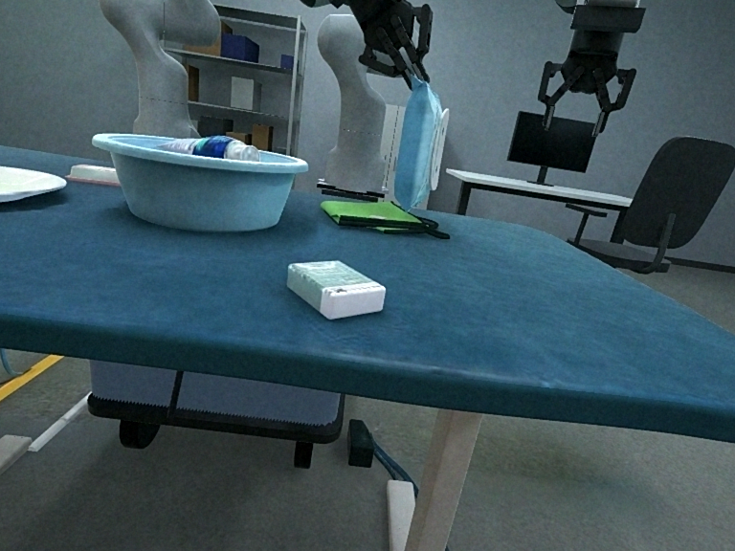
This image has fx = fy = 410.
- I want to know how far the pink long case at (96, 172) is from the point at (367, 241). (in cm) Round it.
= 46
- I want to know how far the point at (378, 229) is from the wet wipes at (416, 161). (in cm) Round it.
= 11
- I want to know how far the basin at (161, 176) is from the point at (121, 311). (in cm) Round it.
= 22
